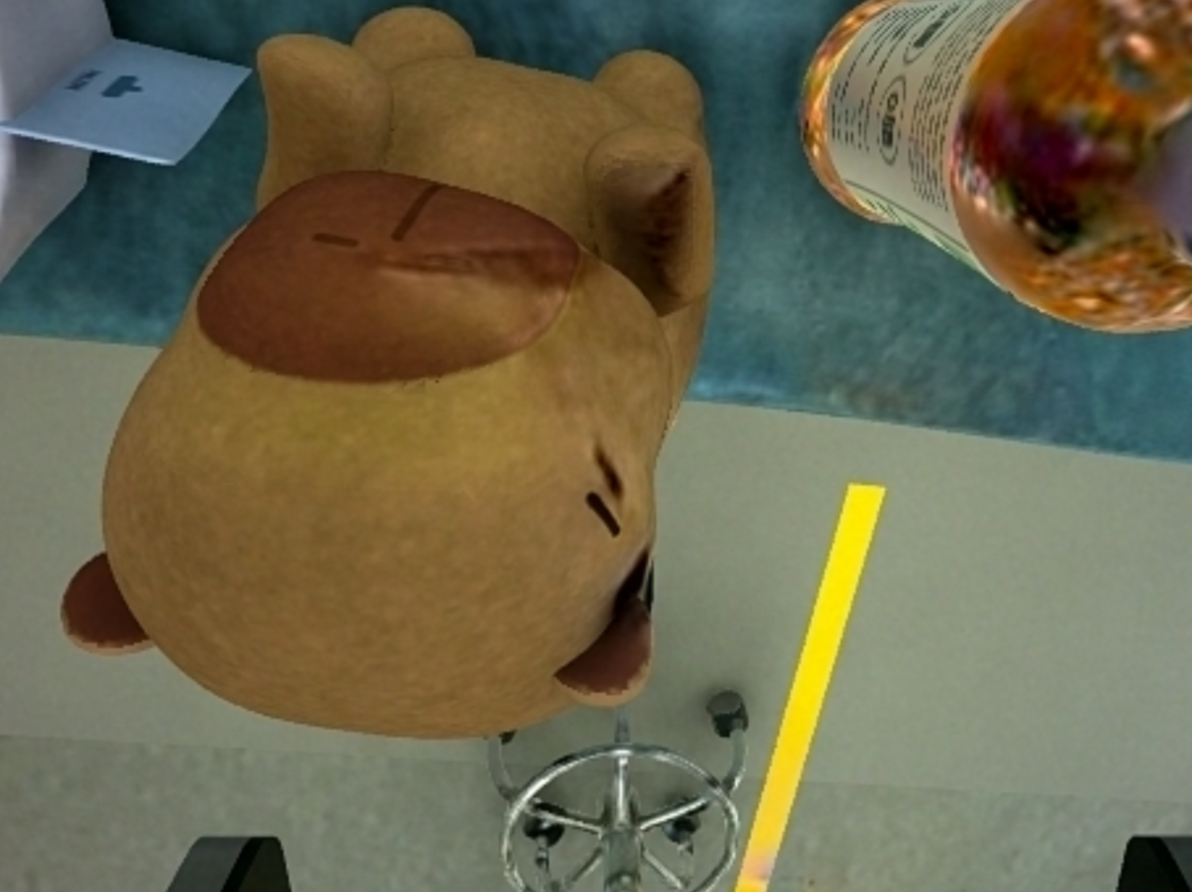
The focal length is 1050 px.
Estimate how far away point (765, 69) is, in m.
0.312
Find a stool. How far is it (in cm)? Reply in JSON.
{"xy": [731, 717], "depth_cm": 126.0}
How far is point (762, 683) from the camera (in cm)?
130.2
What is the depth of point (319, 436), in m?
0.149
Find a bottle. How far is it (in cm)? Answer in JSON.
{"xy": [1054, 148], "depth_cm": 15.6}
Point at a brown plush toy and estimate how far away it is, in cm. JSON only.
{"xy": [424, 392], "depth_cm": 15.3}
